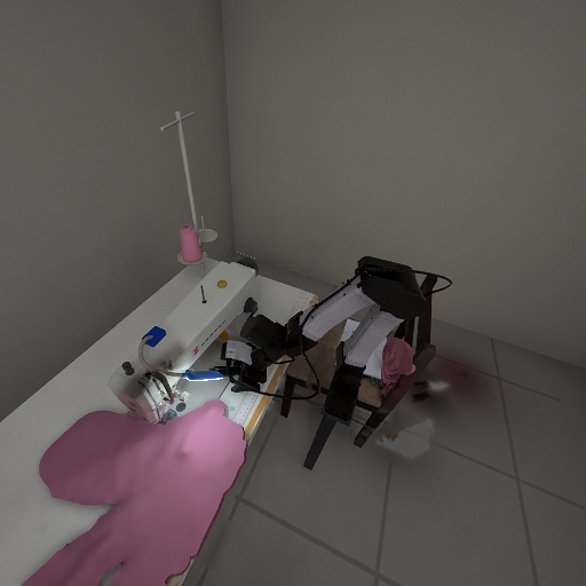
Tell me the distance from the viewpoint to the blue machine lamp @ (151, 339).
about 564 mm
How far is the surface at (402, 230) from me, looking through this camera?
about 1794 mm
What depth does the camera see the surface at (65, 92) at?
about 941 mm
